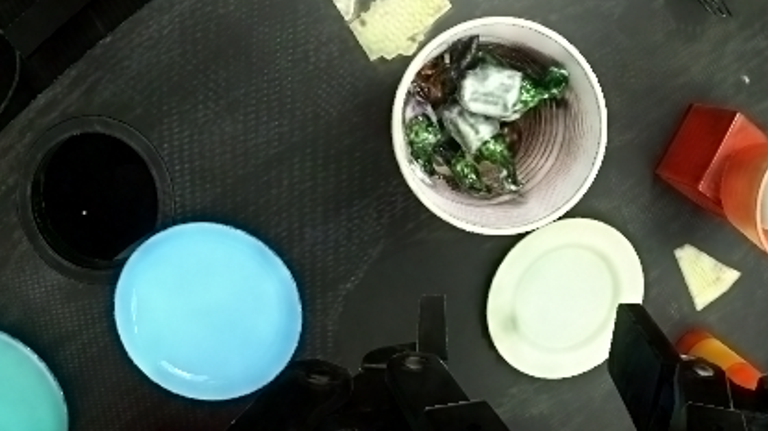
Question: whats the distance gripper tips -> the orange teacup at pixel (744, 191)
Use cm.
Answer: Roughly 16.0 cm.

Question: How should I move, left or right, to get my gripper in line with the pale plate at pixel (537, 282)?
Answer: Right.

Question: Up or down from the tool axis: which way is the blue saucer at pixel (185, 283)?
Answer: Down.

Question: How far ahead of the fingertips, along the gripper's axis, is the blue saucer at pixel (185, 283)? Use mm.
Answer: Roughly 122 mm.

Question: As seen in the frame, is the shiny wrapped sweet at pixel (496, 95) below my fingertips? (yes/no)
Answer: No.

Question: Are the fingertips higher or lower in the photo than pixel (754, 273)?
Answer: Lower.

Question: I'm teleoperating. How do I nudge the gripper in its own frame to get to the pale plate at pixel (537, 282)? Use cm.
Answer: Right 3.4 cm, down 4.9 cm, forward 15.9 cm.

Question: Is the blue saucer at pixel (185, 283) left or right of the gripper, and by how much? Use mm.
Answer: Left 152 mm.

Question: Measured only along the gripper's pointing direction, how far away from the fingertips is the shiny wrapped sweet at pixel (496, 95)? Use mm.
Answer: Roughly 76 mm.

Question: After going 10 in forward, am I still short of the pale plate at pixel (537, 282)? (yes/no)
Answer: No.

